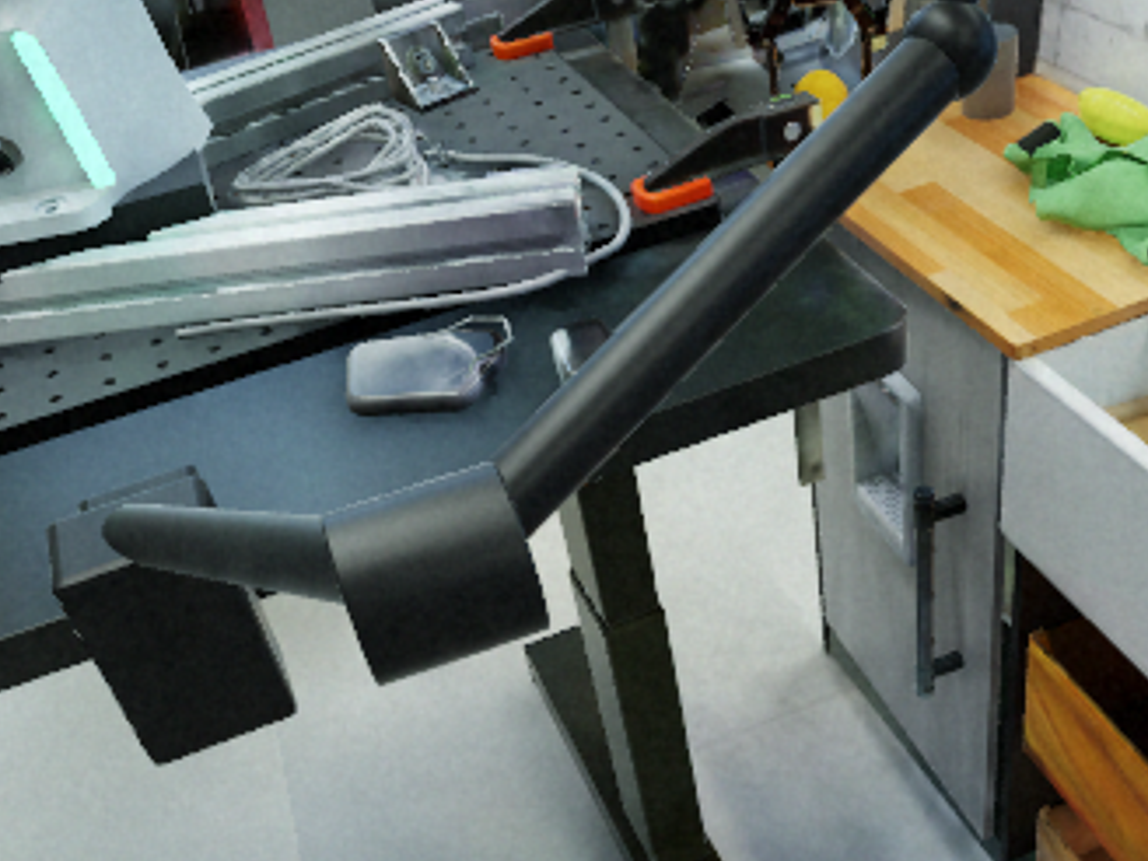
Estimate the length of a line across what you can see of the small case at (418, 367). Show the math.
Real size ≈ 7.5 cm
Endpoints: (347, 372), (506, 362)
Apparent size = √((506 − 347)² + (372 − 362)²) = 159 px
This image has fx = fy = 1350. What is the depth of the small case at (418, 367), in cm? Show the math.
Depth = focal length × real size ÷ apparent size = 1350 × 7.5 ÷ 159 = 63.7 cm
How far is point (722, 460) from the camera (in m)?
1.75
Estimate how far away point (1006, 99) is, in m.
1.06
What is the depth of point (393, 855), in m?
1.33
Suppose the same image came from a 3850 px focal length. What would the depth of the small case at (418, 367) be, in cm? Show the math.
Depth = focal length × real size ÷ apparent size = 3850 × 7.5 ÷ 159 = 181.6 cm
